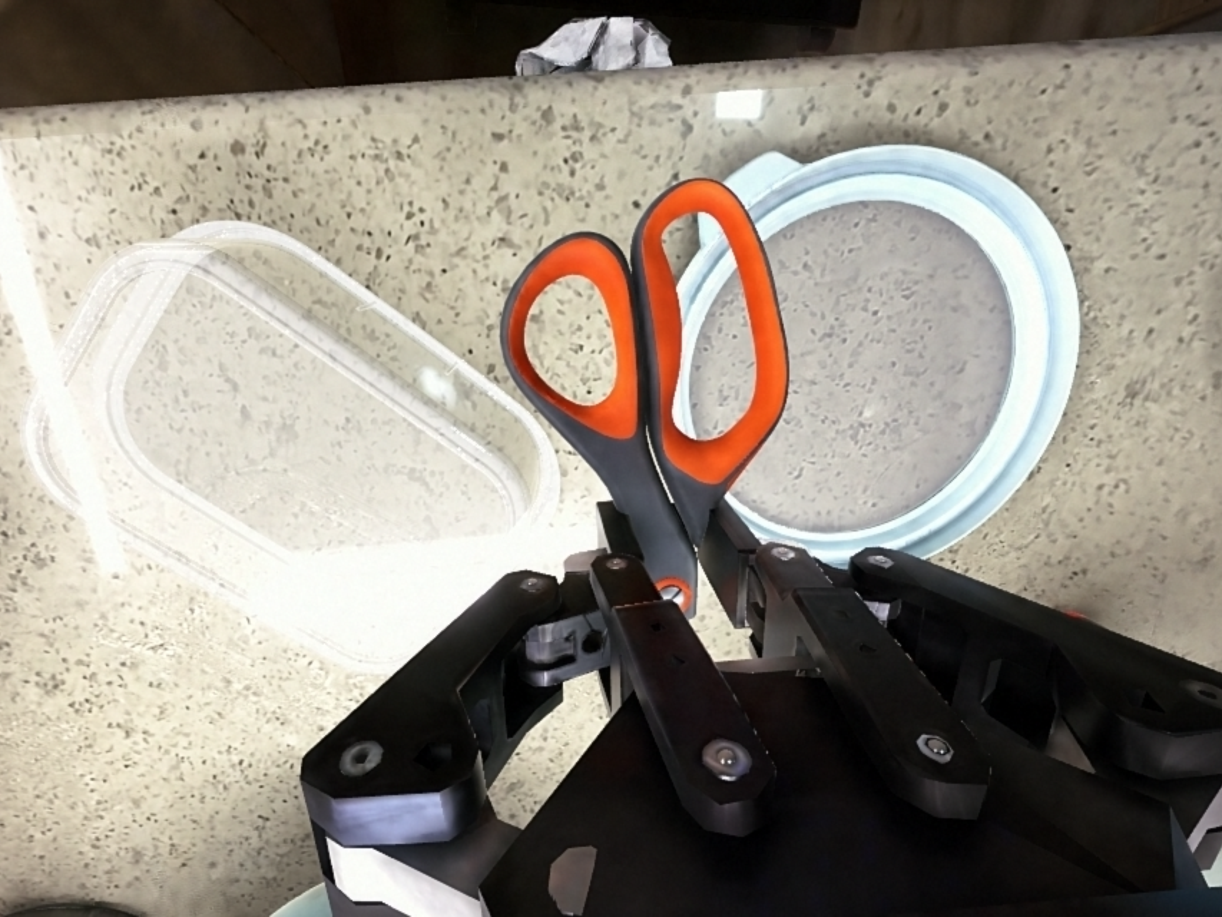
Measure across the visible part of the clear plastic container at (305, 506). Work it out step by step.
Physical span ≈ 13.3 cm
Opposite edges: (209, 594), (379, 298)
Span in pixels = √((379 - 209)² + (594 - 298)²) = 341 px
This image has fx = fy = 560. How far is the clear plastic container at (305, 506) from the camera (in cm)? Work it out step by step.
Distance from the camera = focal length × physical span / span in pixels = 560 × 13.3 / 341 = 21.8 cm
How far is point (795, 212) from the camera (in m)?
0.236
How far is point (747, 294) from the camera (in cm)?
14.5
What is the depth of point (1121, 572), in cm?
30.2
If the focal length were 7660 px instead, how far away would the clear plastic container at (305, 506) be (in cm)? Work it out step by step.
Distance from the camera = focal length × physical span / span in pixels = 7660 × 13.3 / 341 = 298.8 cm
